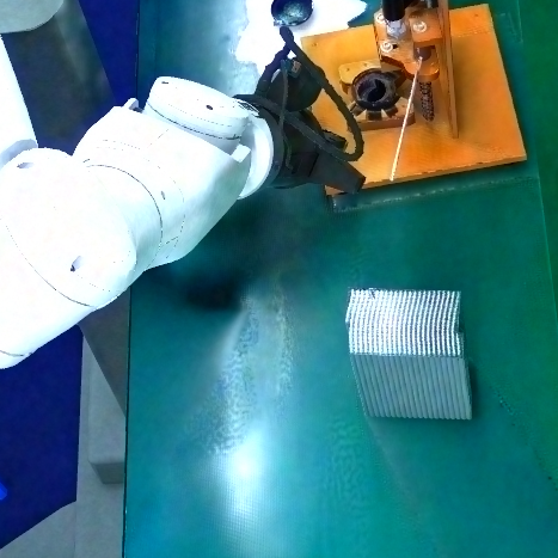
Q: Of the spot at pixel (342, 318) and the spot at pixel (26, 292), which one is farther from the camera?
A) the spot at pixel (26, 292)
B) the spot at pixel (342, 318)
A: B
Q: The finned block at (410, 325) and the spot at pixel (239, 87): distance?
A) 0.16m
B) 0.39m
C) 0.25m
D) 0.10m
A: B
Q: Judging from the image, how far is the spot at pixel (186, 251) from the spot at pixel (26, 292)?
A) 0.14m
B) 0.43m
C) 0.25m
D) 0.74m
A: C
